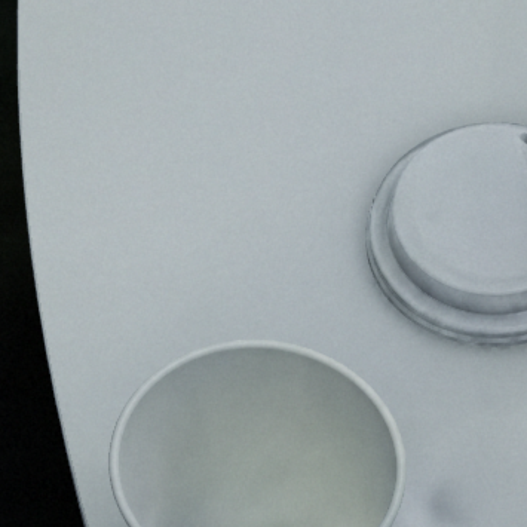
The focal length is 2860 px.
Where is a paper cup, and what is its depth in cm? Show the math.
Pixel: (288, 474)
Edge pixels: (109, 475), (406, 475)
Size in the image = 406 - 109 = 297 px
Physical size ~ 8.8 cm
Depth = focal length * physical size / size in the image = 2860 * 8.8 / 297 = 84.7 cm
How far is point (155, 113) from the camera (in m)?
1.080
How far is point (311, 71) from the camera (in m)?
1.084
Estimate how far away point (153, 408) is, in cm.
88.4
